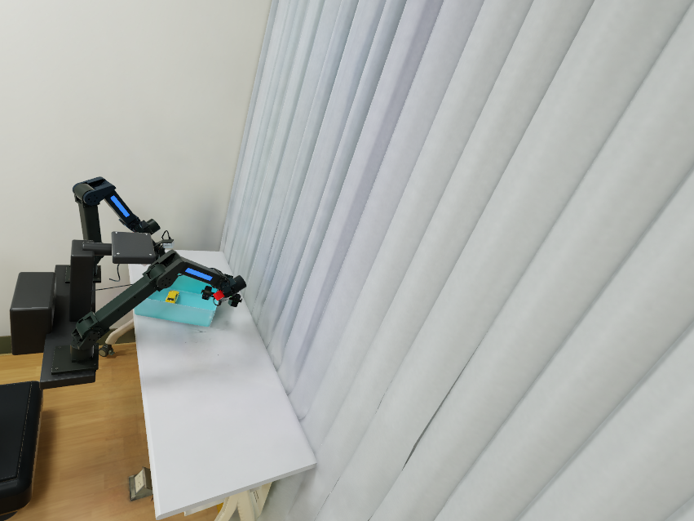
What's the range from the camera to the spot at [158, 236]? Depth: 216 centimeters.
The spot at [201, 179] or the spot at [369, 168]: which one is nearer the camera? It's the spot at [369, 168].
Estimate how far the spot at [158, 236] lies from the spot at [254, 178] in the physical scene. About 69 centimeters apart.
If you measured straight from the spot at [201, 179] to the spot at [197, 118] with a ruler, what would you get? I'd say 32 centimeters.
